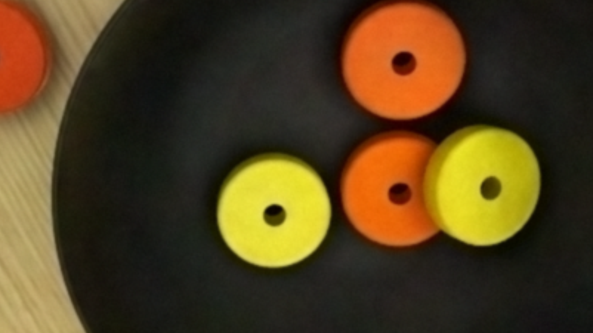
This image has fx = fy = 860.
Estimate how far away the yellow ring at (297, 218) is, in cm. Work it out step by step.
True size: about 3.8 cm
Opposite edges: (274, 152), (274, 267)
Apparent size = 267 - 152 = 115 px
Depth = focal length * true size / apparent size = 860 * 3.8 / 115 = 28.4 cm
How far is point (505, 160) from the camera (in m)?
0.264
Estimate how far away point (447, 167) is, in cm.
25.8
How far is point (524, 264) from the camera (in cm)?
28.0
